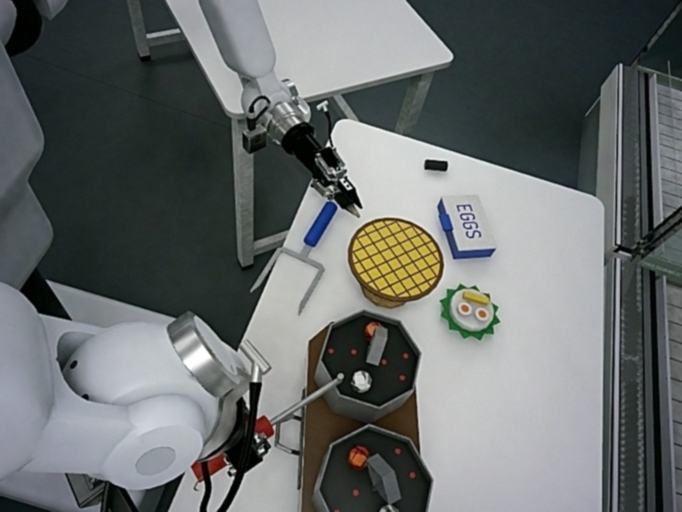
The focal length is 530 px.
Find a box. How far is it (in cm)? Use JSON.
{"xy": [467, 235], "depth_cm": 98.7}
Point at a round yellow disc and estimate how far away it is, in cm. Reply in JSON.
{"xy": [391, 250], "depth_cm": 87.5}
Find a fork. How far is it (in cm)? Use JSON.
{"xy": [312, 239], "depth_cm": 94.5}
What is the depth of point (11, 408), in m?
0.236
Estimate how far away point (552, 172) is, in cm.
218.9
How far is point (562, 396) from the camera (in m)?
0.879
